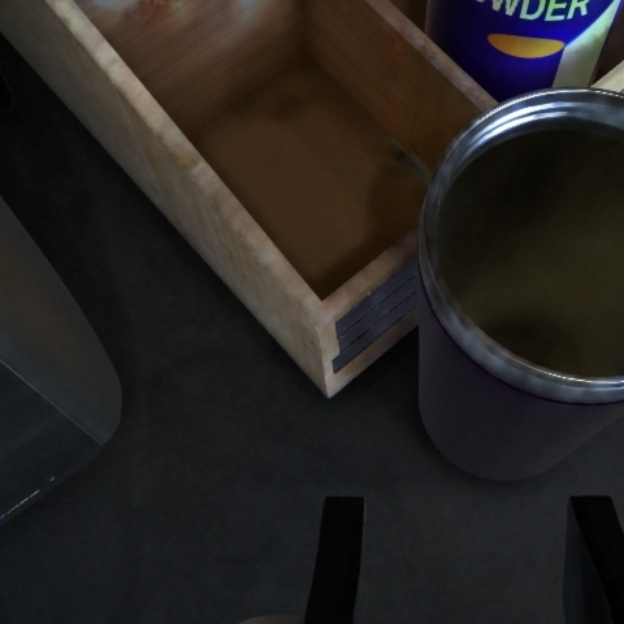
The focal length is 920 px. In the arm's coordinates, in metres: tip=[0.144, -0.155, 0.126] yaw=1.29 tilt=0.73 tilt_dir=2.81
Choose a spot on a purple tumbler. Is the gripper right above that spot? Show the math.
Purple tumbler: pixel (541, 194)
Going straight down, the gripper lands at: (411, 608)
Error right in the image ≈ 0.035 m
Error up in the image ≈ 0.116 m
Image right, in the arm's axes = (cos(yaw), sin(yaw)) = (cos(1.29), sin(1.29)) = (0.277, 0.961)
Image up, in the arm's axes = (-sin(yaw), cos(yaw)) = (-0.961, 0.277)
Move = error right × image right + error up × image up = 0.035 × (0.277, 0.961) + 0.116 × (-0.961, 0.277) = (-0.102, 0.066) m
Goal = tip + move = (0.144, -0.155) + (-0.102, 0.066) = (0.042, -0.089) m
Length of the move = √((-0.102)² + 0.066²) = 0.121 m
Lined up (within 0.02 m)? 0.121 ≥ 0.02, so no
